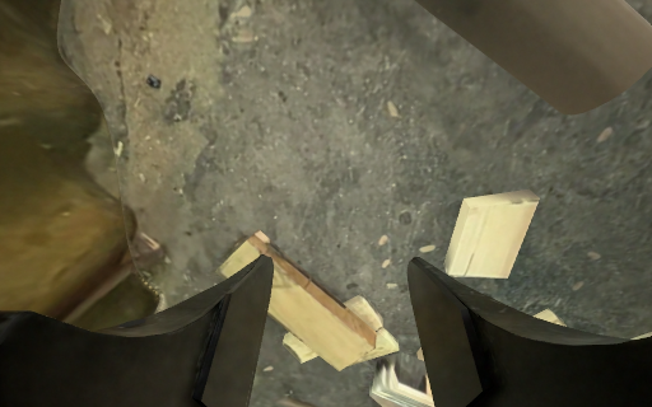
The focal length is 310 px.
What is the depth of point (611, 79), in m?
0.114
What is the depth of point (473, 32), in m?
0.123
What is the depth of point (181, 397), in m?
0.069
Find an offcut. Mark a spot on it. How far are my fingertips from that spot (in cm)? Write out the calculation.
Where the fingertips would meet: at (338, 254), depth ~ 14.2 cm
Offcut: at (481, 242), depth ~ 17.1 cm
Ahead = object depth - fingertip depth = 17.1 - 14.2 = 2.9 cm
Right of the fingertips ~ 8.1 cm
Down from the fingertips ~ -0.2 cm
Distance = sqrt(ahead**2 + right**2 + down**2) = sqrt(2.9**2 + 8.1**2 + (-0.2)**2) = 8.6 cm
